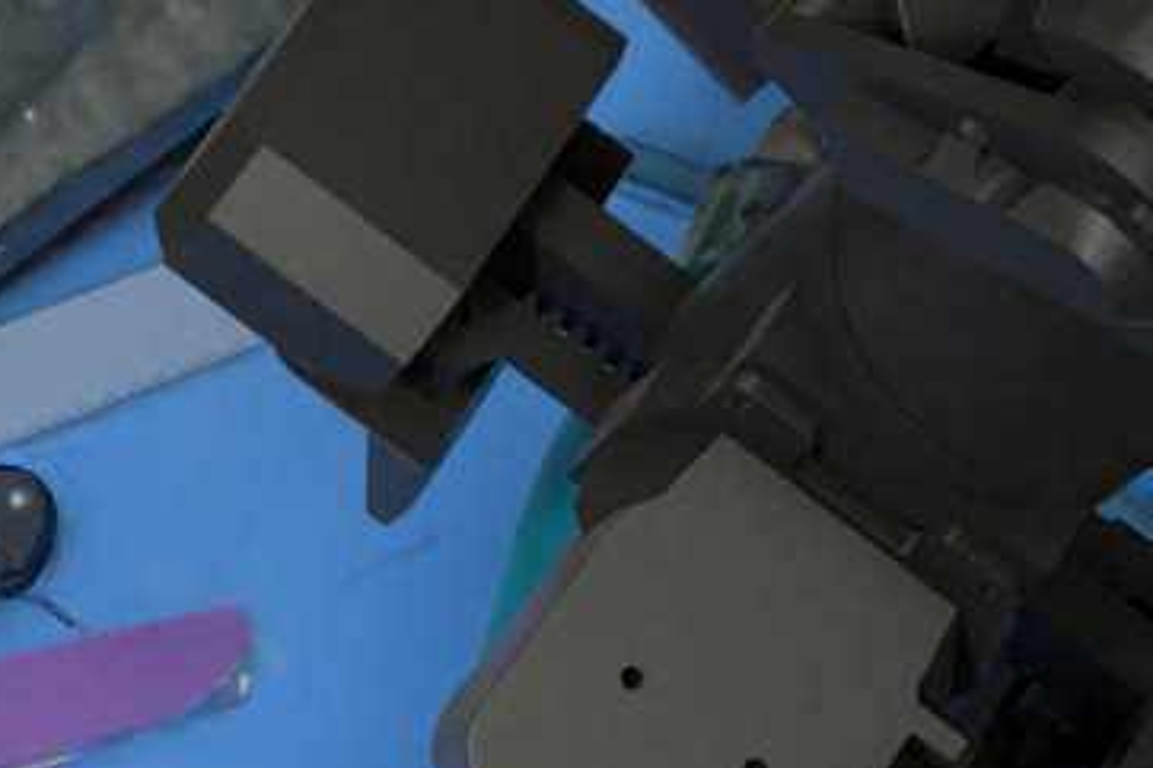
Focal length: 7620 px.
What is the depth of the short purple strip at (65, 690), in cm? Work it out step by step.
Physical size ≈ 1.9 cm
Endpoints: (53, 644), (83, 755)
Apparent size = sqrt((83 - 53)^2 + (755 - 644)^2) = 115 px
Depth = focal length * physical size / apparent size = 7620 * 1.9 / 115 = 125.9 cm
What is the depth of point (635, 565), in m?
0.986
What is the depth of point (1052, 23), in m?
0.866
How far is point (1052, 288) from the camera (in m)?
0.881
